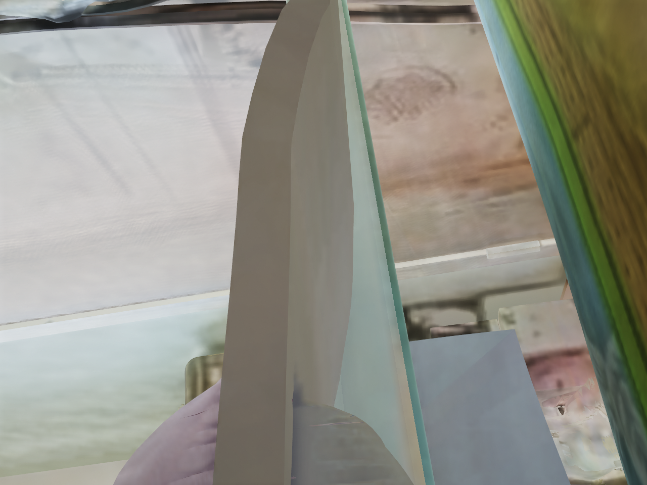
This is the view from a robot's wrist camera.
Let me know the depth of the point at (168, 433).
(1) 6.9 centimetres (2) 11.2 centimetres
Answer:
(1)
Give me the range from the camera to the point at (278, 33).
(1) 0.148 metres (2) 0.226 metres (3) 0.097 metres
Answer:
(3)
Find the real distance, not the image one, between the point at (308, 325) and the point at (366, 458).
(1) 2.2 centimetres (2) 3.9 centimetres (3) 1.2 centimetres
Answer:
(1)
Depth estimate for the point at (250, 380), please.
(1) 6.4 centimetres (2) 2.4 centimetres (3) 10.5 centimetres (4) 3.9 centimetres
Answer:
(1)
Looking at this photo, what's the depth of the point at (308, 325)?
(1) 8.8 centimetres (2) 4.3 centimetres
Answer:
(1)
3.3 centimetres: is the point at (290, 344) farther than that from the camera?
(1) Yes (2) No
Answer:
(1)
